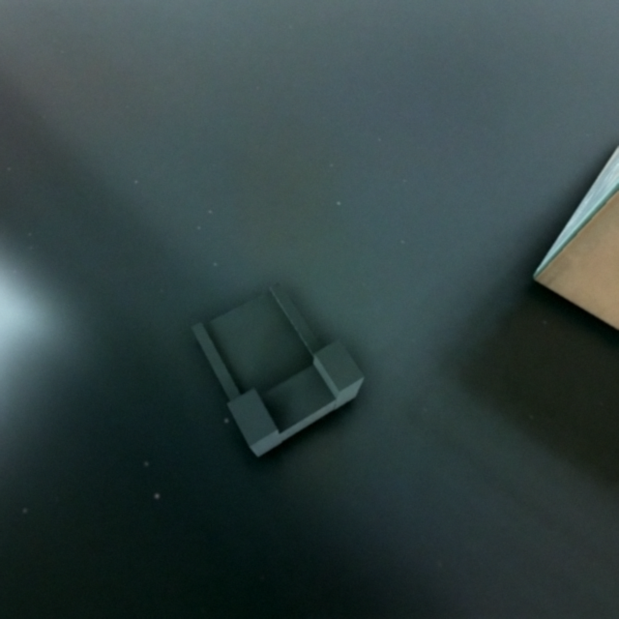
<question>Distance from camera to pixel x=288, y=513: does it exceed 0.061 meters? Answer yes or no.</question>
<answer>Yes.</answer>
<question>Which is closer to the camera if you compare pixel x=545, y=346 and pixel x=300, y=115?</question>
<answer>Pixel x=545, y=346.</answer>
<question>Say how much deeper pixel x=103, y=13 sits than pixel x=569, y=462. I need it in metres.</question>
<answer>~0.093 meters.</answer>
